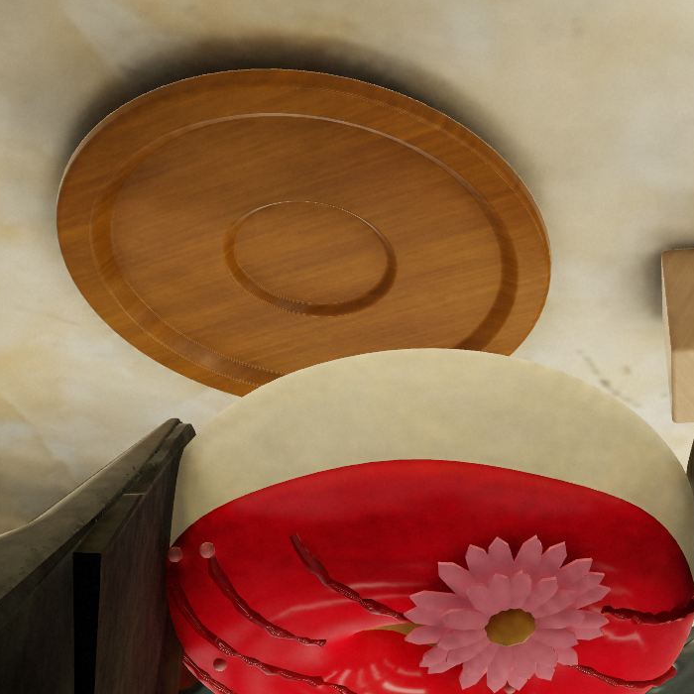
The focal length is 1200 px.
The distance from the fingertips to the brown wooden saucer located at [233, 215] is 128mm.
